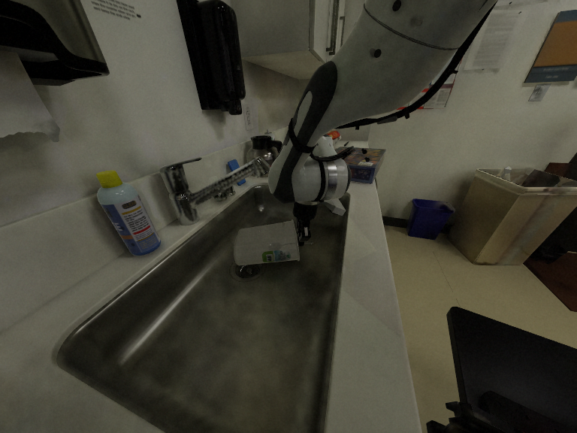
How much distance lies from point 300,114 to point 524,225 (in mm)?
1900

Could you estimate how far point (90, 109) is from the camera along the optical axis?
37.8cm

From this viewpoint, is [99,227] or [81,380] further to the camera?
[99,227]

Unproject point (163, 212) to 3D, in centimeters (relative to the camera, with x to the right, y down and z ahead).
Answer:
(-37.0, -1.2, 54.9)

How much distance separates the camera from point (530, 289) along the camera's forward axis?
128.4 centimetres

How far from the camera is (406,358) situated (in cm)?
25.8

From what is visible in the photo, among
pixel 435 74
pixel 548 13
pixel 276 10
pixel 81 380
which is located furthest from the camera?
pixel 548 13

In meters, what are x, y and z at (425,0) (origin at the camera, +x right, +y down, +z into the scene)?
(0.111, -0.175, 0.150)

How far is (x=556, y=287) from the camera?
50.72 inches

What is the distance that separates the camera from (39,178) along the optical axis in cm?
32.8

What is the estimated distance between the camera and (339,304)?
32.9 cm

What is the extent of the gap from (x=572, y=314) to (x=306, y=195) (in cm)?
196.5

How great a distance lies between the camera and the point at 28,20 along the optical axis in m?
0.179

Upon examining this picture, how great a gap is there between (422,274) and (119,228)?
1775mm

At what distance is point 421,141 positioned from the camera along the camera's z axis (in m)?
1.530

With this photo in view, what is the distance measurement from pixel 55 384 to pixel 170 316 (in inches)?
8.77

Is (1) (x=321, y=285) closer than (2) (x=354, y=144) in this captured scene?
Yes
